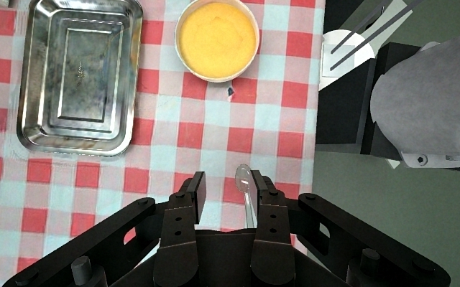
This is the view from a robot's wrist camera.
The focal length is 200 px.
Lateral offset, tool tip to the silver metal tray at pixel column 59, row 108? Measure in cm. left by 27
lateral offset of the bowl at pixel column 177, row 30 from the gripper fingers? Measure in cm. left by 7
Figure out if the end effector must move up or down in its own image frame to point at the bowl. up
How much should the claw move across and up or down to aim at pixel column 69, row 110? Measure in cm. left by 26 / up by 4
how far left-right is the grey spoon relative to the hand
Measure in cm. right by 2
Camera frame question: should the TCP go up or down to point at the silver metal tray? up
